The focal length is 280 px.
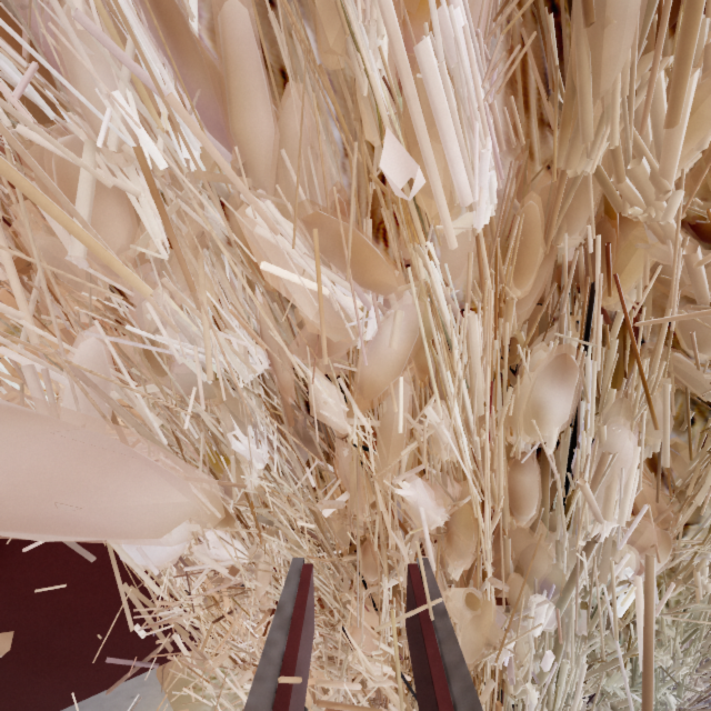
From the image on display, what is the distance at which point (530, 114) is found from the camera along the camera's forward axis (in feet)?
0.441

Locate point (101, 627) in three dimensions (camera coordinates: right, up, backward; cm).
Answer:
(-34.7, -37.1, -38.9)

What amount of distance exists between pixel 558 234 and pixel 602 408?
66mm

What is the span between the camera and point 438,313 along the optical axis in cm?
7.7

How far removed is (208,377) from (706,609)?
0.303 m

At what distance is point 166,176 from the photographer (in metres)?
0.067

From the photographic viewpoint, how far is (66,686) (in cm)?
40.5

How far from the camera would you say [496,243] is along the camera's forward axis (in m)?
0.080

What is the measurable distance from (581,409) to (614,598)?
6.3cm

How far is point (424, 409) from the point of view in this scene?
0.296 ft

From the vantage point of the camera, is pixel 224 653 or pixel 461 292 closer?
pixel 461 292

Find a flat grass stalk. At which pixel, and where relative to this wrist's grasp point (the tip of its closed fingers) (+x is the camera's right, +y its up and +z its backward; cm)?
(353, 481), offset (-0.2, 2.4, -2.4)

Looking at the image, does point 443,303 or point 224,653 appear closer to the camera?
point 443,303

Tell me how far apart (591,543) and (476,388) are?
0.072 metres

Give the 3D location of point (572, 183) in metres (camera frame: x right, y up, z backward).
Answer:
(0.072, 0.057, -0.094)

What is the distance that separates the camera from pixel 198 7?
75mm

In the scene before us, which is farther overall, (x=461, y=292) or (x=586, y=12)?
(x=461, y=292)

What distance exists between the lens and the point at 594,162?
0.065 meters
